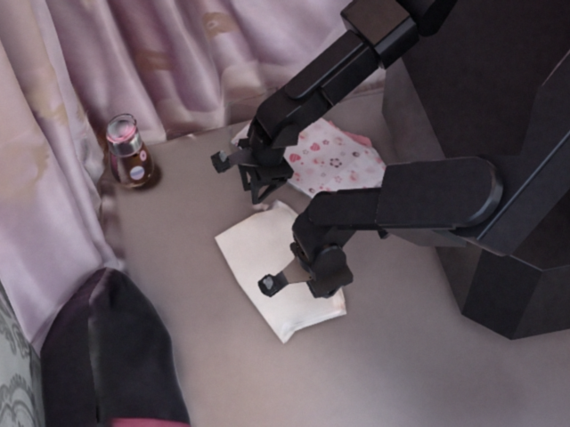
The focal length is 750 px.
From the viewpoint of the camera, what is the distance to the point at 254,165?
4.236ft

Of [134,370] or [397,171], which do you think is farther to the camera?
[134,370]

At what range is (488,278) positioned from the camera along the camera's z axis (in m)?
1.149

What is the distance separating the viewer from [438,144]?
122.0cm

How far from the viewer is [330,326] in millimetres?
1293

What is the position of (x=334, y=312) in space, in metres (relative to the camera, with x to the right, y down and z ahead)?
(0.085, 0.170, 1.294)

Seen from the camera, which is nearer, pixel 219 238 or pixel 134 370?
pixel 134 370

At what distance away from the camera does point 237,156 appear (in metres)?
1.295

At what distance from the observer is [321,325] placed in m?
1.296

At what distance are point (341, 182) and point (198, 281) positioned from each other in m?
0.331

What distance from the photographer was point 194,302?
1.330 metres

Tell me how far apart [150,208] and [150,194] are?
0.117 ft

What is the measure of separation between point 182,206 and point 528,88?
0.665 m

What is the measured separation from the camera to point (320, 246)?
1.088 m

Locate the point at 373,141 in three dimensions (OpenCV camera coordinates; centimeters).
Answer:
(18.1, -14.6, 154.4)

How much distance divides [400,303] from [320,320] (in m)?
0.146

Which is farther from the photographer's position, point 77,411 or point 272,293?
point 272,293
